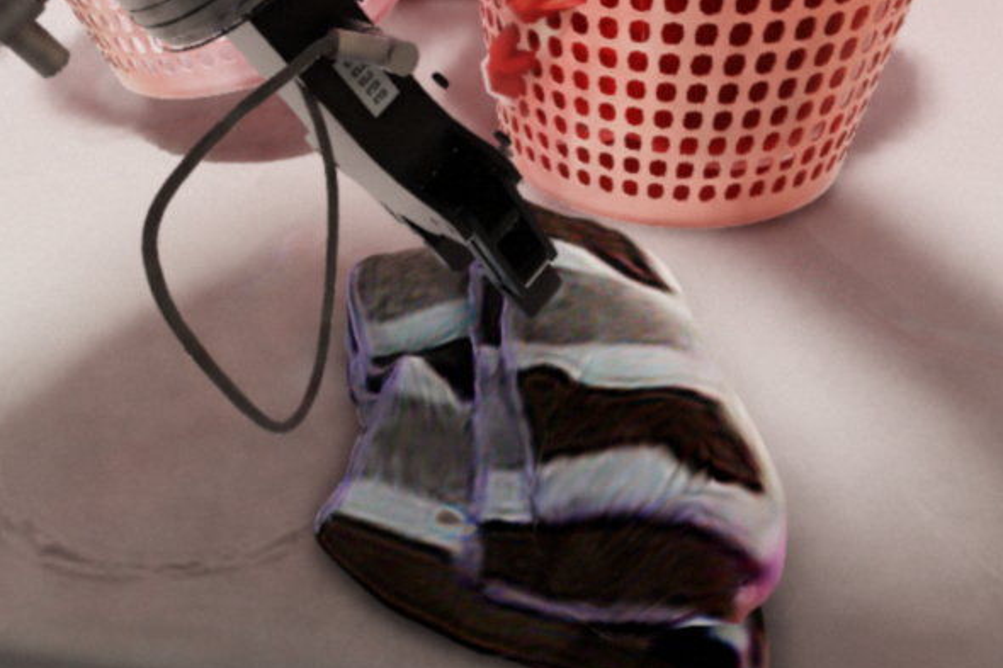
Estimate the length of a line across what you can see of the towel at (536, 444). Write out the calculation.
Physical span ≈ 14.8 cm
Edges: (359, 420), (778, 478)
Apparent span = √((778 - 359)² + (478 - 420)²) = 423 px
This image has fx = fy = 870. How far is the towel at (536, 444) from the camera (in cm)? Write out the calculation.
Distance = focal length × physical span / apparent span = 870 × 14.8 / 423 = 30.4 cm
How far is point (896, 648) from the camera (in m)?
0.270
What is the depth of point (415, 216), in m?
0.274
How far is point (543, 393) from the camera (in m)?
0.316
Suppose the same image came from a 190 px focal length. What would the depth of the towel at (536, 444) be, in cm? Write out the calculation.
Distance = focal length × physical span / apparent span = 190 × 14.8 / 423 = 6.6 cm
